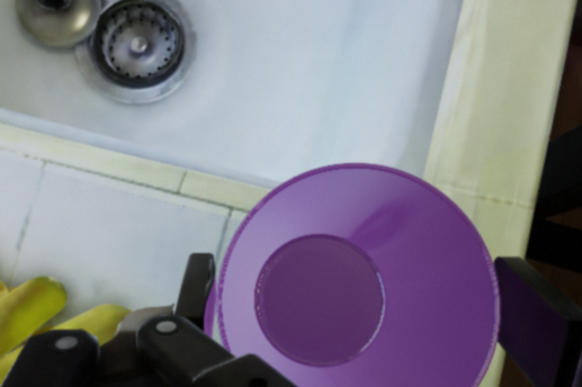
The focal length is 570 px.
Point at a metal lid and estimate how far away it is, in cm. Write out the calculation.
Location: (50, 18)
Endpoints: (15, 7), (101, 7)
Apparent size = 101 - 15 = 86 px
Actual size: about 7.4 cm
Distance = focal length * actual size / apparent size = 570 * 7.4 / 86 = 49.0 cm
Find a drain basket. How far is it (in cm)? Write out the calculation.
Location: (124, 42)
Endpoints: (105, 72), (166, 11)
Apparent size = sqrt((166 - 105)^2 + (72 - 11)^2) = 86 px
Actual size: about 8.2 cm
Distance = focal length * actual size / apparent size = 570 * 8.2 / 86 = 54.3 cm
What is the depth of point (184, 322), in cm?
11.3
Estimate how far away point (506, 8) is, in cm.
33.0
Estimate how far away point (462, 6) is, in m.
0.359
